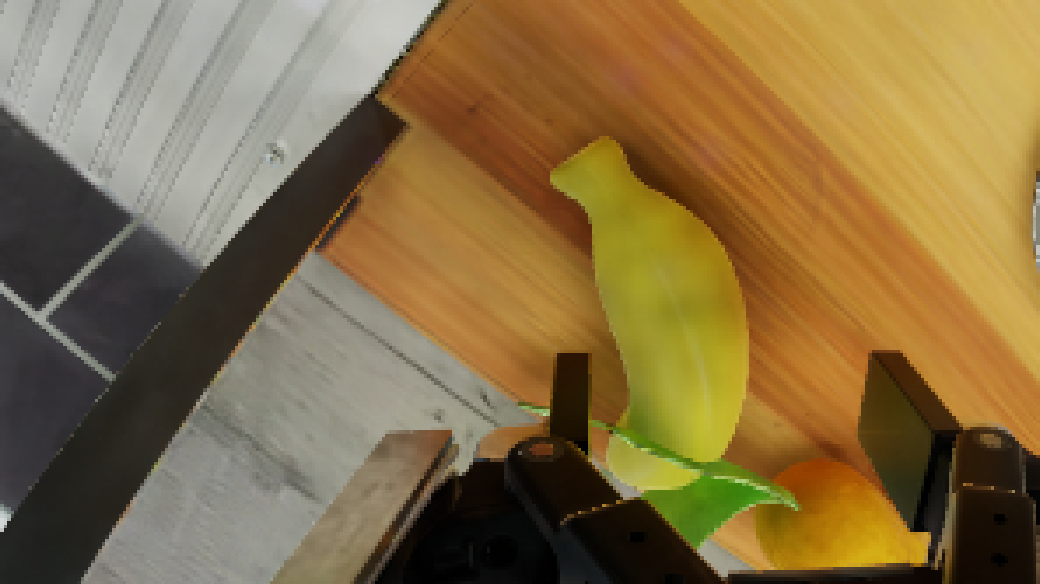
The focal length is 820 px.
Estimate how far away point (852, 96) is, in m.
0.165
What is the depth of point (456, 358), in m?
0.222
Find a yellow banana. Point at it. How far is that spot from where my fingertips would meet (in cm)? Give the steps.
Where the fingertips would meet: at (727, 381), depth ≈ 17.3 cm
Yellow banana: at (656, 330), depth ≈ 16.9 cm
Ahead = object depth − fingertip depth = 16.9 − 17.3 = -0.4 cm
Right of the fingertips ≈ -1.6 cm
Down from the fingertips ≈ -1.1 cm
Distance = √(ahead² + right² + down²) = √((-0.4)² + (-1.6)² + (-1.1)²) = 2.0 cm
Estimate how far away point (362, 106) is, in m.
0.176
